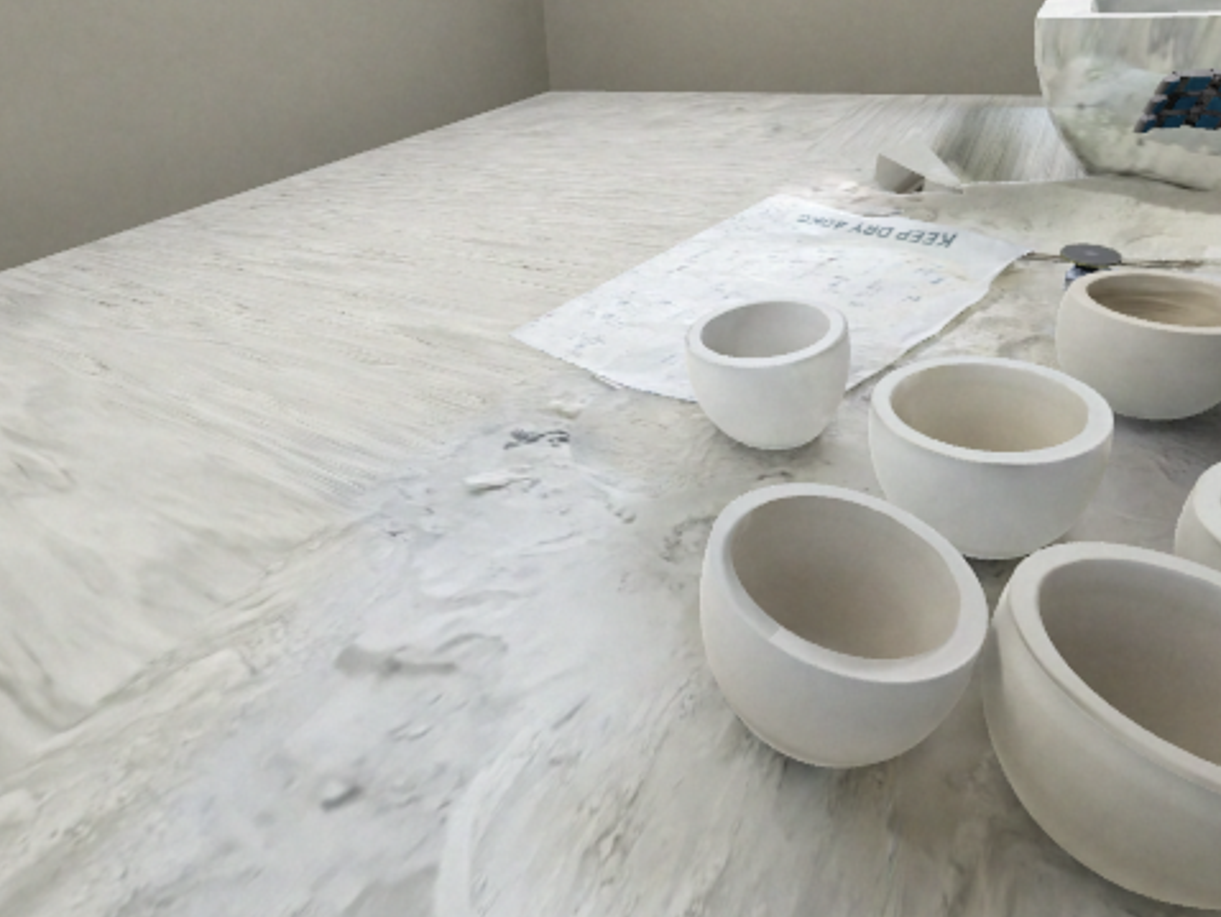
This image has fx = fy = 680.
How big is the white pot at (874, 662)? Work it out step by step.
Actual size ≈ 24.1 cm
Opposite edges: (791, 755), (877, 498)
Apparent size = √((877 − 791)² + (755 − 498)²) = 271 px
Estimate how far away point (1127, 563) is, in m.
0.559
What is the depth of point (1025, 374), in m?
0.801
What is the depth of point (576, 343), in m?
1.327
